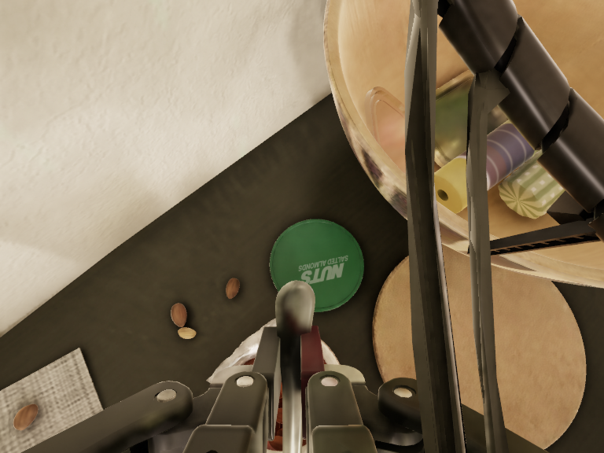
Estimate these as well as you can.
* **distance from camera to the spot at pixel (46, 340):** 0.291 m
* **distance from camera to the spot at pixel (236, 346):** 0.293 m
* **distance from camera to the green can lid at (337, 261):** 0.313 m
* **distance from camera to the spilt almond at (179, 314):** 0.292 m
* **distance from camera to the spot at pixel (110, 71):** 0.188 m
